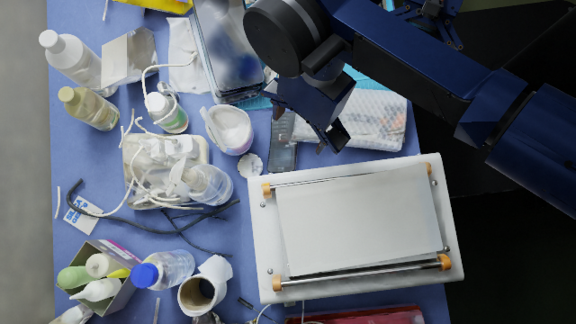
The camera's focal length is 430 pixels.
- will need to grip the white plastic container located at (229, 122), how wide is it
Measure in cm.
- about 6.9 centimetres
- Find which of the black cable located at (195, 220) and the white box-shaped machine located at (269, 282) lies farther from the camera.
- the black cable
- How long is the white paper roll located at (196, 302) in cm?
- about 9.9 centimetres
